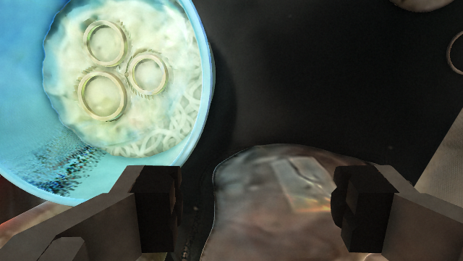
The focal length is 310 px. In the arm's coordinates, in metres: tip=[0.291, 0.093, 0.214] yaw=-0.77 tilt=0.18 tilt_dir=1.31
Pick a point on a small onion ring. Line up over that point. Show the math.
Small onion ring: at (160, 61)
Where the gripper would land: (259, 104)
Offset right in the picture ≈ -0.079 m
Offset up in the picture ≈ 0.038 m
Picture right, in the arm's axes = (cos(yaw), sin(yaw)) = (cos(-0.77), sin(-0.77)) = (0.718, -0.696)
Picture up, in the arm's axes = (-sin(yaw), cos(yaw)) = (0.696, 0.718)
Move = offset right × picture right + offset up × picture up = -0.079 × (0.718, -0.696) + 0.038 × (0.696, 0.718) = (-0.030, 0.082) m
Target = tip + move = (0.291, 0.093) + (-0.030, 0.082) = (0.261, 0.175) m
Length of the move = √((-0.030)² + 0.082²) = 0.087 m
Lined up before moving (within 0.02 m)? 0.087 ≥ 0.02, so no
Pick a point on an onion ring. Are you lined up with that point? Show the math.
Onion ring: at (116, 61)
Where the gripper would land: (259, 104)
Offset right in the picture ≈ -0.115 m
Offset up in the picture ≈ 0.039 m
Picture right, in the arm's axes = (cos(yaw), sin(yaw)) = (cos(-0.77), sin(-0.77)) = (0.718, -0.696)
Picture up, in the arm's axes = (-sin(yaw), cos(yaw)) = (0.696, 0.718)
Move = offset right × picture right + offset up × picture up = -0.115 × (0.718, -0.696) + 0.039 × (0.696, 0.718) = (-0.055, 0.108) m
Target = tip + move = (0.291, 0.093) + (-0.055, 0.108) = (0.236, 0.201) m
Length of the move = √((-0.055)² + 0.108²) = 0.121 m
Lined up (within 0.02 m)? 0.121 ≥ 0.02, so no
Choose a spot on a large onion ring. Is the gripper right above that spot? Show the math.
Large onion ring: at (111, 76)
Where the gripper would land: (259, 104)
Offset right in the picture ≈ -0.121 m
Offset up in the picture ≈ 0.027 m
Picture right, in the arm's axes = (cos(yaw), sin(yaw)) = (cos(-0.77), sin(-0.77)) = (0.718, -0.696)
Picture up, in the arm's axes = (-sin(yaw), cos(yaw)) = (0.696, 0.718)
Move = offset right × picture right + offset up × picture up = -0.121 × (0.718, -0.696) + 0.027 × (0.696, 0.718) = (-0.068, 0.104) m
Target = tip + move = (0.291, 0.093) + (-0.068, 0.104) = (0.223, 0.197) m
Length of the move = √((-0.068)² + 0.104²) = 0.124 m
Lined up (within 0.02 m)? 0.124 ≥ 0.02, so no
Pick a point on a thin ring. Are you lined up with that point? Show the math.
Thin ring: at (459, 71)
Where the gripper would land: (259, 104)
Offset right in the picture ≈ 0.169 m
Offset up in the picture ≈ 0.031 m
Picture right, in the arm's axes = (cos(yaw), sin(yaw)) = (cos(-0.77), sin(-0.77)) = (0.718, -0.696)
Picture up, in the arm's axes = (-sin(yaw), cos(yaw)) = (0.696, 0.718)
Move = offset right × picture right + offset up × picture up = 0.169 × (0.718, -0.696) + 0.031 × (0.696, 0.718) = (0.143, -0.095) m
Target = tip + move = (0.291, 0.093) + (0.143, -0.095) = (0.434, -0.002) m
Length of the move = √(0.143² + (-0.095)²) = 0.172 m
Lined up (within 0.02 m)? 0.172 ≥ 0.02, so no
